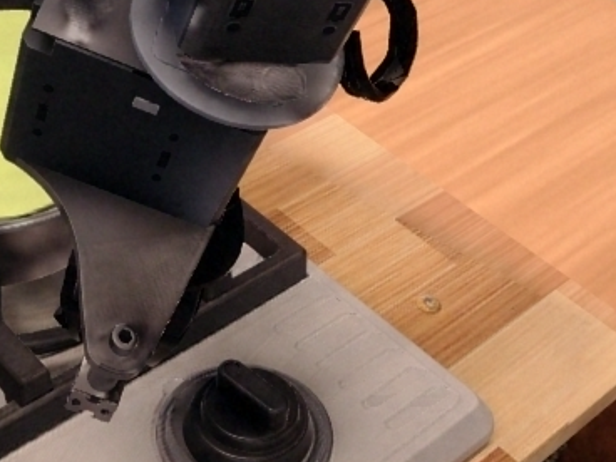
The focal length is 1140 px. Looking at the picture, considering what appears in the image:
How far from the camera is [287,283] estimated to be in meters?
0.361

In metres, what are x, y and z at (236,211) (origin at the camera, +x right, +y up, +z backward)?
(-0.015, 0.004, -0.243)

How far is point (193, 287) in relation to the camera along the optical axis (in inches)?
9.11

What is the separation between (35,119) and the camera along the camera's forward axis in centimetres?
21.0

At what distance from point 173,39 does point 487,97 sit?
1.144ft

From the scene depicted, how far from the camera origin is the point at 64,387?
1.019 ft

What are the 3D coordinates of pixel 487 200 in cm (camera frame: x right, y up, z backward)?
(7.4, 1.3, -47.1)

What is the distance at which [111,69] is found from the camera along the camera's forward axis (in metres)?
0.194

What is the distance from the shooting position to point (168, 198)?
0.730 ft

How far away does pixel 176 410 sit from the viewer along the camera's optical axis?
0.319m

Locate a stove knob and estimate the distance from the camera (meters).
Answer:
(221, 426), 0.301 meters

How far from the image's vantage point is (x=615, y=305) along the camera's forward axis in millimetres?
433

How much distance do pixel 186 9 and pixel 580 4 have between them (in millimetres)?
454

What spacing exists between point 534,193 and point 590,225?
27mm
